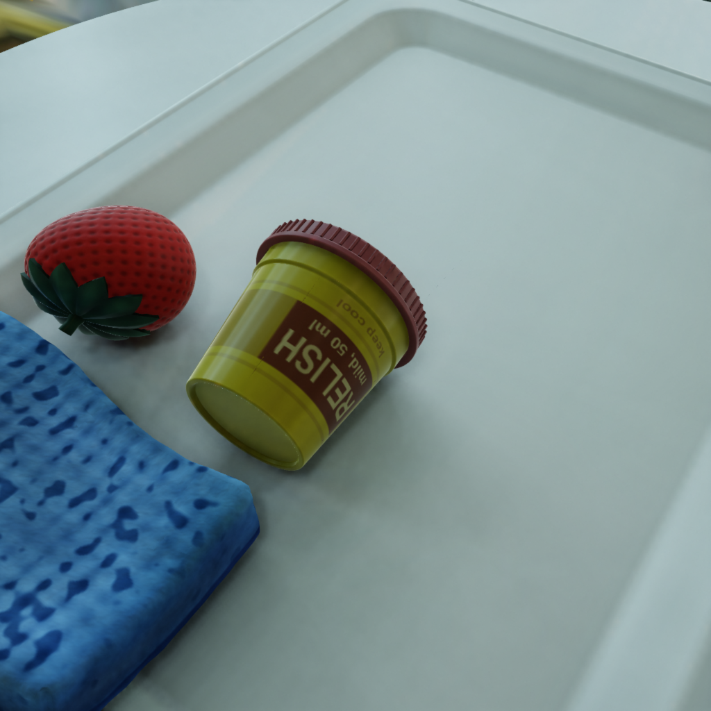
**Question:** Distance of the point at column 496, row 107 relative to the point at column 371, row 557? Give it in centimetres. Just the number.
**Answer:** 21.2

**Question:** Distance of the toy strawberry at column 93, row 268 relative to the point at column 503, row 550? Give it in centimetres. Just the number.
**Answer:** 12.9

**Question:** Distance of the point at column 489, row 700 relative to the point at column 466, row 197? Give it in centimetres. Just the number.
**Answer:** 18.0

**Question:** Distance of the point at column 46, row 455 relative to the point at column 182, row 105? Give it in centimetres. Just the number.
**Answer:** 17.3

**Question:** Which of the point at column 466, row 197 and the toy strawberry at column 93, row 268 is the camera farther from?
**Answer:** point at column 466, row 197

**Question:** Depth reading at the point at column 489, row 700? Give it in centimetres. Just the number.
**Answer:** 18.5

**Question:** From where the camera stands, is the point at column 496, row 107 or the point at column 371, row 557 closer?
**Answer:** point at column 371, row 557

